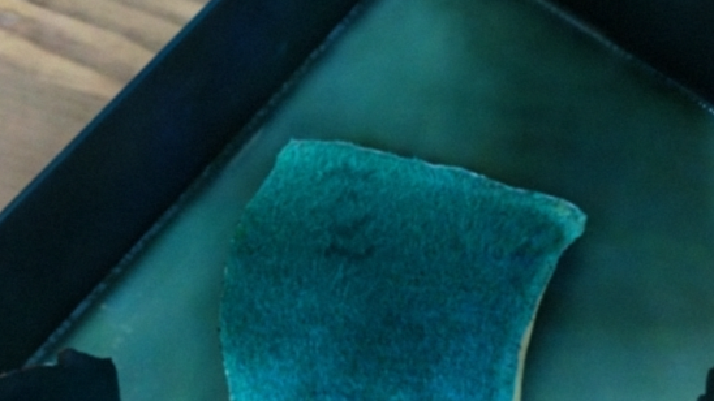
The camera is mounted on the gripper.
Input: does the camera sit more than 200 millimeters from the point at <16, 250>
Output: No.
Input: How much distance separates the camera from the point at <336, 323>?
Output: Around 132 millimeters.
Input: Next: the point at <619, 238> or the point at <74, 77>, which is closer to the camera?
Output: The point at <619, 238>.
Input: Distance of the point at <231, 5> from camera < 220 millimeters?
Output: Yes.
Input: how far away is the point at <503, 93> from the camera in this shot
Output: Around 174 millimeters.
